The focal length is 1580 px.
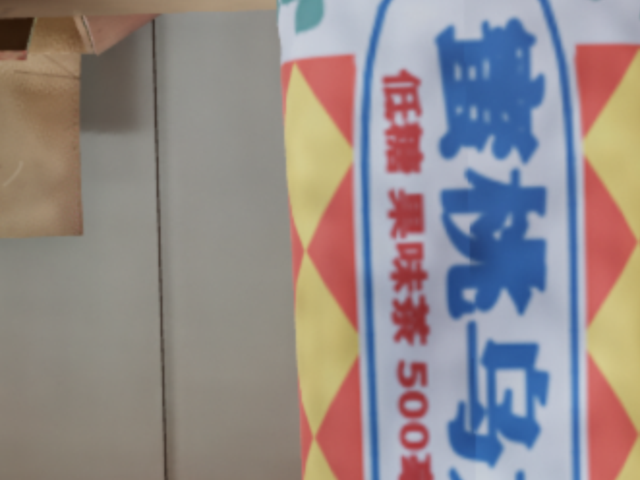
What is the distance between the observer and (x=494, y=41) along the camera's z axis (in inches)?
8.96

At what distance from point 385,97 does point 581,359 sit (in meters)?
0.047

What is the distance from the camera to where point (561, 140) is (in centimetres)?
22.7

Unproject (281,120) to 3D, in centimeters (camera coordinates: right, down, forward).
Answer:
(-2.0, -6.2, 82.2)

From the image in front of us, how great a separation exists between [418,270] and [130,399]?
0.606 metres

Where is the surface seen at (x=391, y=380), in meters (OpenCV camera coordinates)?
(0.010, 0.020, 0.230)

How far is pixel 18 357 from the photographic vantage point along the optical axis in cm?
82.0

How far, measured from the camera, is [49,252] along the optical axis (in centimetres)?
82.0

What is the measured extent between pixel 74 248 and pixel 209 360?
91mm

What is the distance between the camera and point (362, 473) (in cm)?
23.1

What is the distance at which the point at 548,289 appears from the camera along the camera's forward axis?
22.7 cm

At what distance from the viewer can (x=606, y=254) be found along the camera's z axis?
22.7 centimetres

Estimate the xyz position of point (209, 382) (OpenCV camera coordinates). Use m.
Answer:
(-0.057, 0.074, 0.820)

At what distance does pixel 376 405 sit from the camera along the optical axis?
0.756 ft

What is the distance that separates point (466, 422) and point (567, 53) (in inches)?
2.16

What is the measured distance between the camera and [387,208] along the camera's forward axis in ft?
0.754
